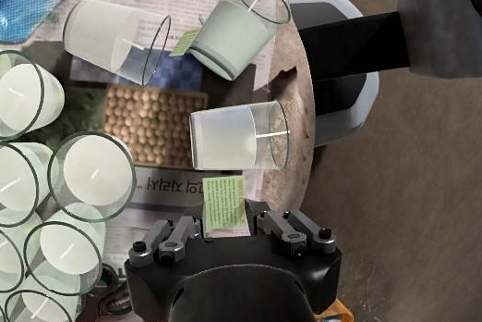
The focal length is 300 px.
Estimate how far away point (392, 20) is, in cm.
52.8
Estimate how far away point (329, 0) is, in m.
0.731
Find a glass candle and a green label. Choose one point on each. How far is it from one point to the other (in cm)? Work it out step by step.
Glass candle: pixel (249, 5), depth ≈ 23.6 cm
Green label: pixel (226, 207), depth ≈ 23.1 cm
Difference in the image plane ≈ 17.2 cm
Depth difference = 23.6 − 23.1 = 0.5 cm
Distance = √(difference in the image plane² + depth difference²) = √(17.2² + 0.5²) = 17.2 cm
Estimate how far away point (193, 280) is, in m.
0.090
